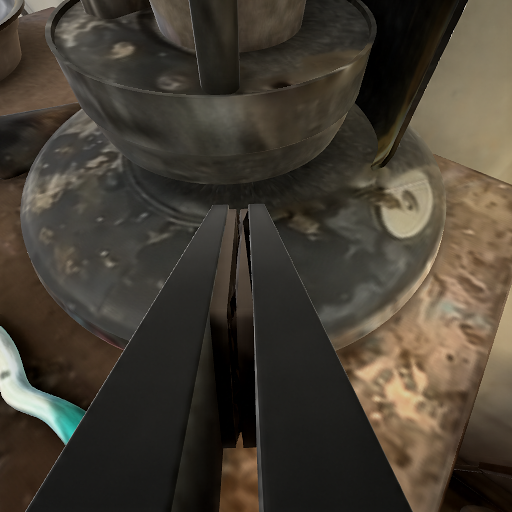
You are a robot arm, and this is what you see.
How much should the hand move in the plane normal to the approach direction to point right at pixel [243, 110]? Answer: Right: 0.1 centimeters and up: 3.5 centimeters.
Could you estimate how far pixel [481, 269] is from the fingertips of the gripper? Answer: 13.4 centimeters.
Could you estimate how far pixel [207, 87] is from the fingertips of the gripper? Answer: 4.9 centimeters.
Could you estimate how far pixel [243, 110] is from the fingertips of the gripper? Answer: 4.3 centimeters.
